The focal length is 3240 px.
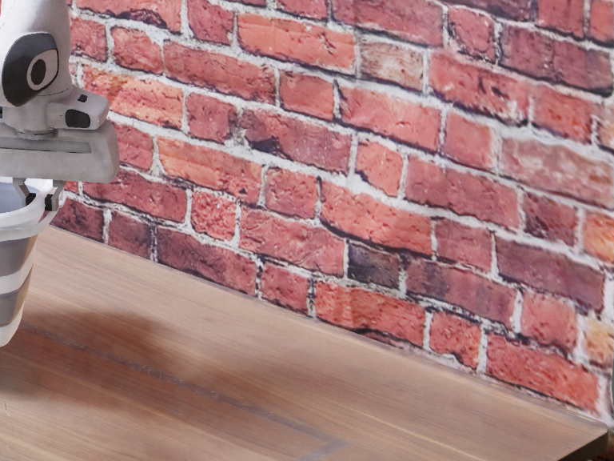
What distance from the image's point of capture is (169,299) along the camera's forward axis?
14.428 ft

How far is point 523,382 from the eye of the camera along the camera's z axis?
4125mm

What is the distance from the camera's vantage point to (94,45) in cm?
446.7

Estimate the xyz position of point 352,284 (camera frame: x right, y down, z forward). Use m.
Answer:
(0.060, 0.071, 4.281)

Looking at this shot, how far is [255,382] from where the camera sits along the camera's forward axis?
4.157 m

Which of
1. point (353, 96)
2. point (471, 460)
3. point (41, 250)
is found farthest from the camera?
point (41, 250)

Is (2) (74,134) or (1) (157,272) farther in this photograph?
(1) (157,272)

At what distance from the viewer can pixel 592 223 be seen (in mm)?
3982

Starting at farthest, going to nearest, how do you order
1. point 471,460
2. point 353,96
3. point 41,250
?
point 41,250 → point 353,96 → point 471,460

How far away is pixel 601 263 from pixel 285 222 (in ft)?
1.732

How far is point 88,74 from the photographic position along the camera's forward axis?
449.4cm

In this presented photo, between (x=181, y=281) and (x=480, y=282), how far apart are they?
504 millimetres

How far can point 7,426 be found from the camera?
4.030m

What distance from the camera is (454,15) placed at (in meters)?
4.056

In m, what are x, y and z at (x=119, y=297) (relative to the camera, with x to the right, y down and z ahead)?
(-0.255, 0.091, 4.403)

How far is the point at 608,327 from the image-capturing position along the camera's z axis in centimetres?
400.2

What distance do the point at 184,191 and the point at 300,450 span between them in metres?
0.596

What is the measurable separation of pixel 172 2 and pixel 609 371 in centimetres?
81.0

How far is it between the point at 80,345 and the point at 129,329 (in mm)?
82

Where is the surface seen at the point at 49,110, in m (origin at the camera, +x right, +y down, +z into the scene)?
(-0.319, -0.149, 3.999)

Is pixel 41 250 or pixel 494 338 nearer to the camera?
pixel 494 338

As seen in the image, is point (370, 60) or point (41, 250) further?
point (41, 250)

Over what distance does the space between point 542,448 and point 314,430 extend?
284 millimetres
